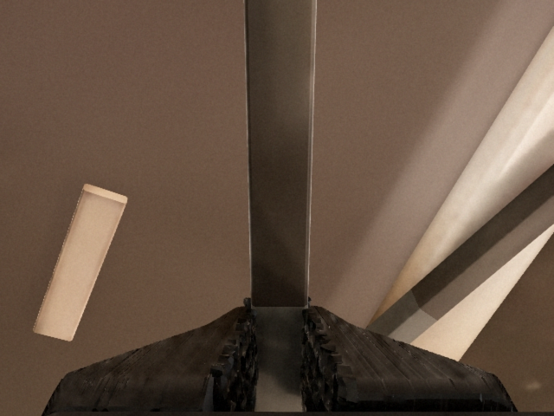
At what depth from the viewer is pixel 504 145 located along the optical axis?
25.1 centimetres

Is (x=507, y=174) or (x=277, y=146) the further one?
(x=507, y=174)

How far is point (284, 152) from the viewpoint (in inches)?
4.69

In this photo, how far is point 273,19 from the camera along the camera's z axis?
10.8 centimetres

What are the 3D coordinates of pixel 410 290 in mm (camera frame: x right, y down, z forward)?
(60, 37, 281)

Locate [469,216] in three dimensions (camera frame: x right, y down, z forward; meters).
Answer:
(0.081, 0.003, 0.265)

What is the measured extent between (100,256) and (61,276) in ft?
0.067

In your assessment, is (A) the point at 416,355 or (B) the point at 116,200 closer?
(A) the point at 416,355

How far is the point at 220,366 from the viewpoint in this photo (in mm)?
80

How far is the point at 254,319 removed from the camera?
136 millimetres

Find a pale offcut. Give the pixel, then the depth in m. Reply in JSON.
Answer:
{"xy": [56, 307], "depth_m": 0.282}

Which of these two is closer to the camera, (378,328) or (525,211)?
(525,211)

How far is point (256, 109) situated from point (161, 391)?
0.057 meters

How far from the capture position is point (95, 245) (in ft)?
0.876

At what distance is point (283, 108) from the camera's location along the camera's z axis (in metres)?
0.115

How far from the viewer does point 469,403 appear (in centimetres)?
7.5

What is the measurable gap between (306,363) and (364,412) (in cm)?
5.9

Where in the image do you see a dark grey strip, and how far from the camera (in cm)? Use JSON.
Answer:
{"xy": [460, 263], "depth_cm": 26.6}

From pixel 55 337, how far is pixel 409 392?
0.249 m
